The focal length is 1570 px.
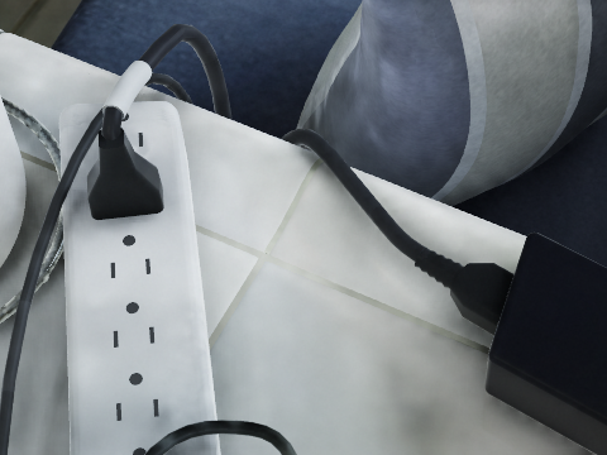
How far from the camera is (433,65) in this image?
0.852 m

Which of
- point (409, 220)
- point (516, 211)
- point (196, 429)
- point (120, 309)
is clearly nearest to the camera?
point (196, 429)

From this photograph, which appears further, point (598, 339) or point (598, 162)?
point (598, 162)

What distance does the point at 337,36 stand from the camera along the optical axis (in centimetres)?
129.7

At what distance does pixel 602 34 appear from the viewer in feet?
3.014

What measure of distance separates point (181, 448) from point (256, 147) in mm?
143

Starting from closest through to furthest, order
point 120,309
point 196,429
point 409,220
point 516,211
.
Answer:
point 196,429, point 120,309, point 409,220, point 516,211

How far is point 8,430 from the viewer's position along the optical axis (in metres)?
0.533

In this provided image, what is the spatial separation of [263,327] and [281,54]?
0.731m

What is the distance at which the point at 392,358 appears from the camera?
572 mm

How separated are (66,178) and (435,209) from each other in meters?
0.140

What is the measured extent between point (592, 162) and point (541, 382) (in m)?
0.716

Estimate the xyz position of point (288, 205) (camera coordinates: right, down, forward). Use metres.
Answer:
(-0.006, -0.009, 0.608)

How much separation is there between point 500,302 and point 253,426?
10.1 cm

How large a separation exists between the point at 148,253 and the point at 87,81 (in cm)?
10.6

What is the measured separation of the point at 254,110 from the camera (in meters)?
1.262

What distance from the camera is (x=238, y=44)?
1.297 m

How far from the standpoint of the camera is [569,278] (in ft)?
1.811

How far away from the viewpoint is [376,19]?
0.829m

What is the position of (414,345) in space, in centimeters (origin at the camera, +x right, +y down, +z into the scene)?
(4.0, 4.3, 57.4)

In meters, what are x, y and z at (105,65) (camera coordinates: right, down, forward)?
(-0.162, -0.133, 1.289)

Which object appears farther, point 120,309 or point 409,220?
point 409,220

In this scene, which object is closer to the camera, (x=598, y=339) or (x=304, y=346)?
(x=598, y=339)
